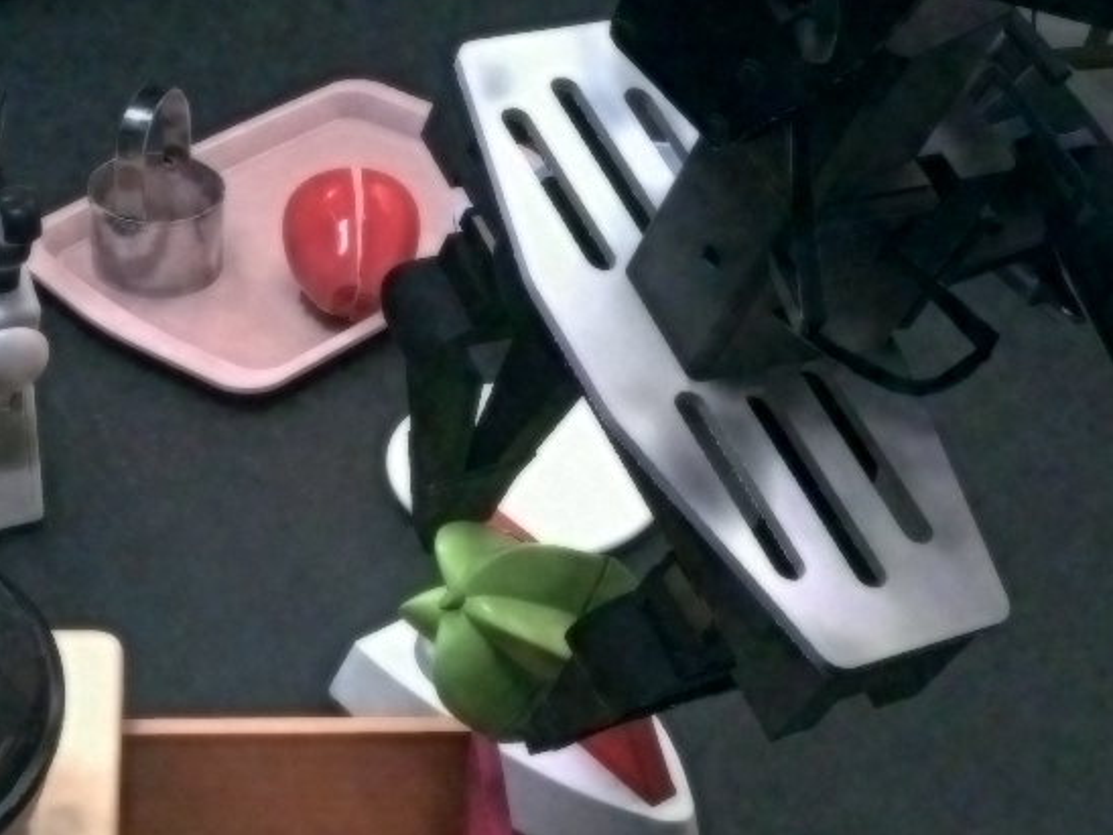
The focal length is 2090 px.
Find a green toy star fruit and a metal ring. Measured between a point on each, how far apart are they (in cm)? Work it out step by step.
Green toy star fruit: pixel (502, 659), depth ≈ 46.1 cm
Metal ring: pixel (157, 242), depth ≈ 81.9 cm
Offset across the image ≈ 18.2 cm
Depth offset = 81.9 - 46.1 = 35.8 cm
Distance = √(offset across the image² + depth offset²) = √(18.2² + 35.8²) = 40.2 cm
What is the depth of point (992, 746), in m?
0.658
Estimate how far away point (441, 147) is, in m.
0.428
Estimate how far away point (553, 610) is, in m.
0.462
